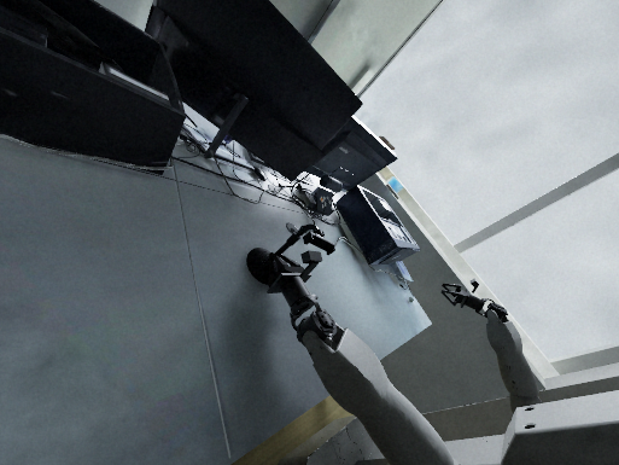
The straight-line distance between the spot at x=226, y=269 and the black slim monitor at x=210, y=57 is 603 mm.
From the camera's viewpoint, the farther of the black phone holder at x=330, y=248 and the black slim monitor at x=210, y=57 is the black slim monitor.
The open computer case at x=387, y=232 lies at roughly 1132 mm from the camera.
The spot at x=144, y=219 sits 463 mm from the camera.
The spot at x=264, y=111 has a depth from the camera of 745 mm.
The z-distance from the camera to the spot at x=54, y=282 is 305 mm.
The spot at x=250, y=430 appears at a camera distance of 376 mm.
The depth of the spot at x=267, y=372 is 458 mm.
